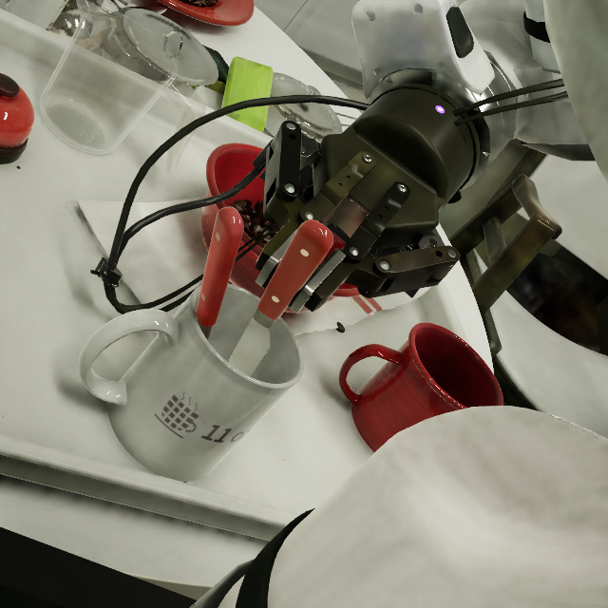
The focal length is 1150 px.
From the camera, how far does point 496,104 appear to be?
706 mm

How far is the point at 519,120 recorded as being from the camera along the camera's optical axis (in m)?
0.741

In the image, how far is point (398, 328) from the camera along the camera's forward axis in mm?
1010

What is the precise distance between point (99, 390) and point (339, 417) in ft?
0.765

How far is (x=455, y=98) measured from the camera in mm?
696

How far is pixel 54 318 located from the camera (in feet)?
2.402

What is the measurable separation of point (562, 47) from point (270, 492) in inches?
20.81

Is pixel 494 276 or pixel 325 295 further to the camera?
pixel 494 276

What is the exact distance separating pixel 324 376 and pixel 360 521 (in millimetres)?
630

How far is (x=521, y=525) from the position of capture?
0.731ft

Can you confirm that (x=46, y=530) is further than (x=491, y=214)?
No

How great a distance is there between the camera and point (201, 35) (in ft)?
3.908

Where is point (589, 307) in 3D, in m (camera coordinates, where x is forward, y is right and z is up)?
(2.298, 0.571, -0.007)

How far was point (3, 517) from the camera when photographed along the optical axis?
1.989 feet

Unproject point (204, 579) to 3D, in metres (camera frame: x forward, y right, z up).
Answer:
(0.666, -0.058, -0.160)

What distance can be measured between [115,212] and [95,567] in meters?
0.366

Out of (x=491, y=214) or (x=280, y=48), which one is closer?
(x=280, y=48)
